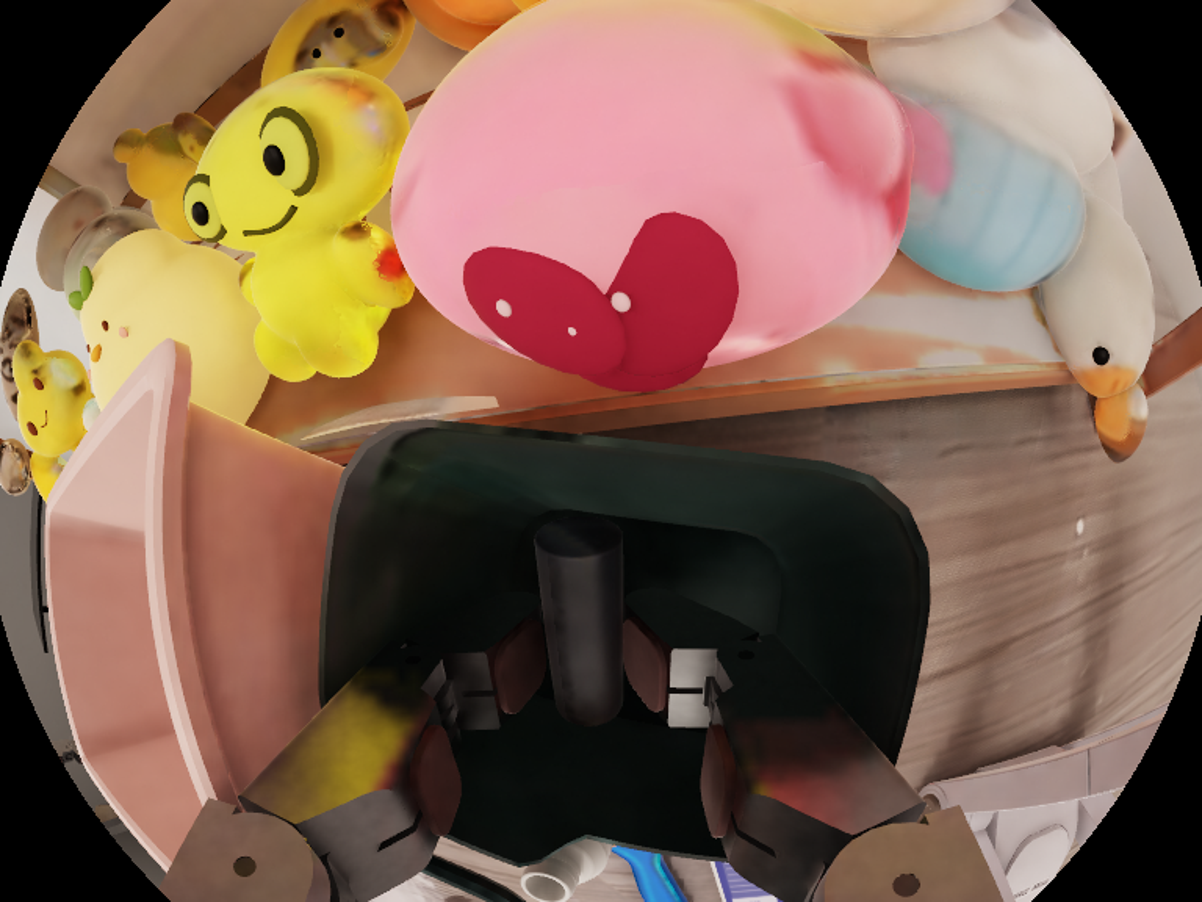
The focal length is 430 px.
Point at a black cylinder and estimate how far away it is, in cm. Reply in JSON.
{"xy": [584, 592], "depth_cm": 13.3}
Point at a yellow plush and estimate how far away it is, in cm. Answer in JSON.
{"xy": [299, 152], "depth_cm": 10.8}
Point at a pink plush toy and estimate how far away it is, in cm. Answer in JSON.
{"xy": [716, 122], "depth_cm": 6.6}
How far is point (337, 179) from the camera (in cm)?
13.1
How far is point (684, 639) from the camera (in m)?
0.123
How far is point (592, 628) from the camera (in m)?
0.139
